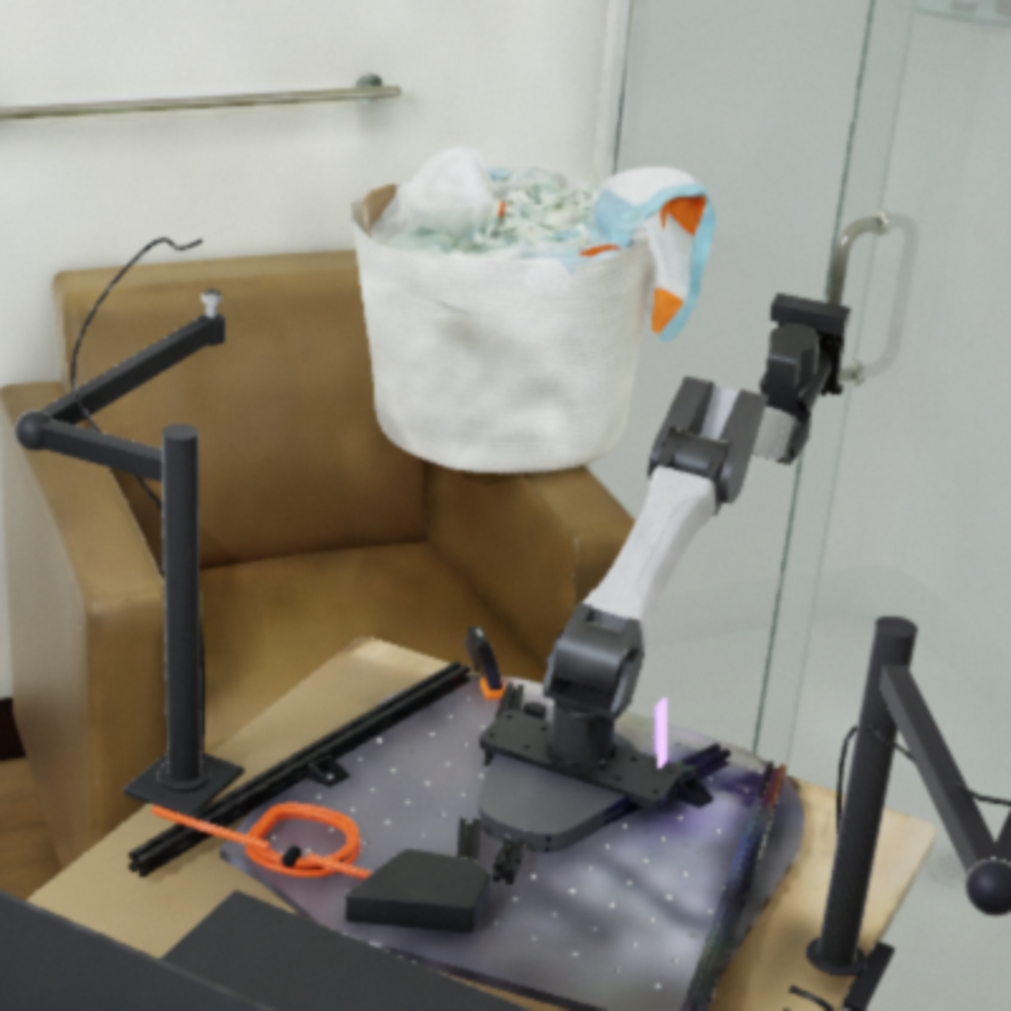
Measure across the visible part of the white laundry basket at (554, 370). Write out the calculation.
Real size ≈ 39.0 cm
Endpoints: (366, 316), (636, 363)
Size in the image = √((636 − 366)² + (363 − 316)²) = 274 px
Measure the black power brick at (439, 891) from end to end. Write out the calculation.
Real size ≈ 12.0 cm
Endpoints: (359, 883), (489, 896)
Size in the image = √((489 − 359)² + (896 − 883)²) = 131 px
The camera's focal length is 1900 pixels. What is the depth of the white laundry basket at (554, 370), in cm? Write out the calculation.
Depth = focal length × real size / size in the image = 1900 × 39.0 / 274 = 270.4 cm
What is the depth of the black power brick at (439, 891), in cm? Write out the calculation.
Depth = focal length × real size / size in the image = 1900 × 12.0 / 131 = 174.0 cm
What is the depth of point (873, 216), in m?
2.38
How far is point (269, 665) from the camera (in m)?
2.66
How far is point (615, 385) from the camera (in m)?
2.69
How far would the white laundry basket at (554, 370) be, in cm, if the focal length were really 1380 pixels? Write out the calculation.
Depth = focal length × real size / size in the image = 1380 × 39.0 / 274 = 196.4 cm
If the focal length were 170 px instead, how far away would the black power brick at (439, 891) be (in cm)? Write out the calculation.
Depth = focal length × real size / size in the image = 170 × 12.0 / 131 = 15.6 cm
